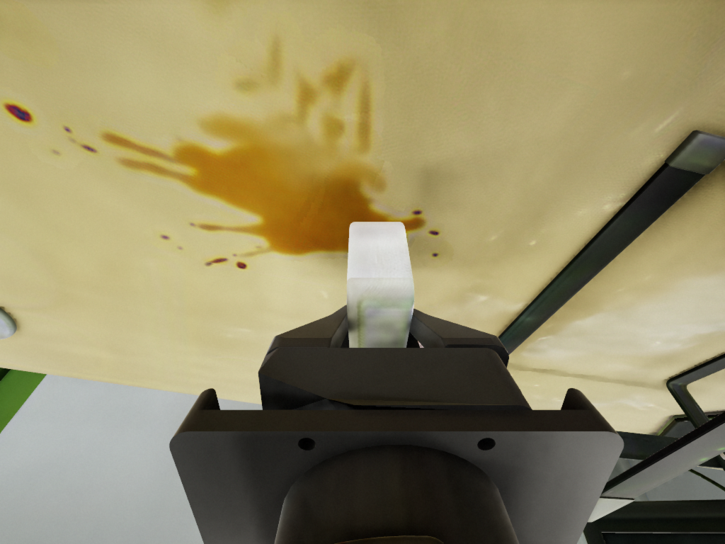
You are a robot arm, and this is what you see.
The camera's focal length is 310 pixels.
Q: Quick one: fingertip distance to the black laptop stand at <684, 159>?
[a] 9.9 cm [b] 18.3 cm
A: b
